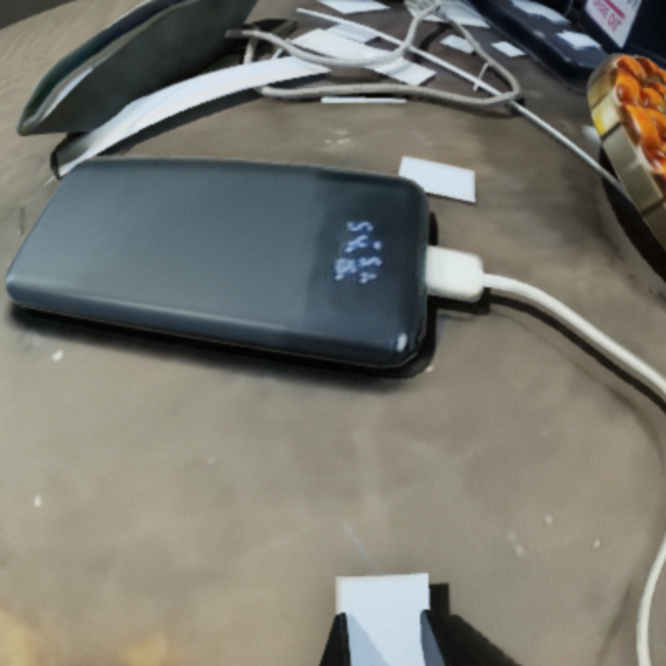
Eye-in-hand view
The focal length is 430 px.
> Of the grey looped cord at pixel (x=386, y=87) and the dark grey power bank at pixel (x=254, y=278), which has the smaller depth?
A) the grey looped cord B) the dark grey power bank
B)
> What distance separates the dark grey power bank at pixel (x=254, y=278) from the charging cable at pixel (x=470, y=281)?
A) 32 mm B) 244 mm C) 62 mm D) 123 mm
C)
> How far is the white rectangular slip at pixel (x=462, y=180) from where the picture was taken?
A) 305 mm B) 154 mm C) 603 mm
B)
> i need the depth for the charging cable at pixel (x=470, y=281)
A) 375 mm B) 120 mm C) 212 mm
B)
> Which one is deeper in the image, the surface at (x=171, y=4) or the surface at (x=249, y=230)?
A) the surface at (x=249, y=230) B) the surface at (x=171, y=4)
B)
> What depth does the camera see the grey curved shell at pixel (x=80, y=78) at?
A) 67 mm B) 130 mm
B)
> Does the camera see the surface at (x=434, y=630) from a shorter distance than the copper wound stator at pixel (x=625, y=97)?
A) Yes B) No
A)
